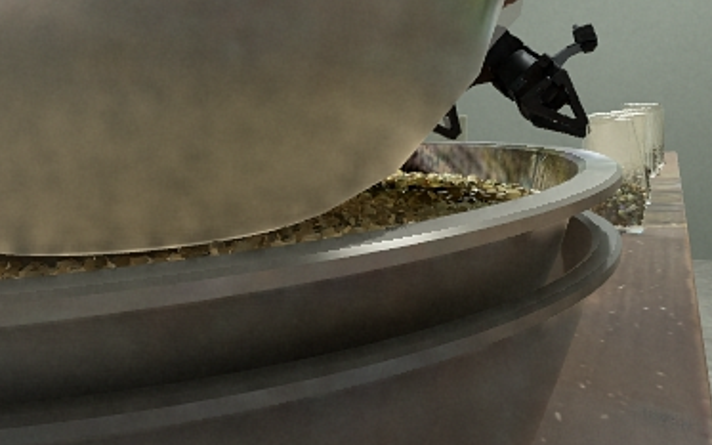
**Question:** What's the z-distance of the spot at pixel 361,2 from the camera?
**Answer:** About 12.5 cm

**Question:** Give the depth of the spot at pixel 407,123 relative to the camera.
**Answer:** About 17.2 cm

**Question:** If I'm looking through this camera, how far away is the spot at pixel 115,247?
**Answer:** About 16.4 cm

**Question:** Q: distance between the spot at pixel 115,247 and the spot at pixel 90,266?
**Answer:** About 1.0 cm

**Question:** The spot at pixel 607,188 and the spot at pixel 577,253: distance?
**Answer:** About 8.4 cm

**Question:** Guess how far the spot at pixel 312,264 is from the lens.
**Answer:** About 8.5 cm

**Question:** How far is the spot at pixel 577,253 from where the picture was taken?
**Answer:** About 21.8 cm

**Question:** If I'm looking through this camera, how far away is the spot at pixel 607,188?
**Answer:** About 14.0 cm

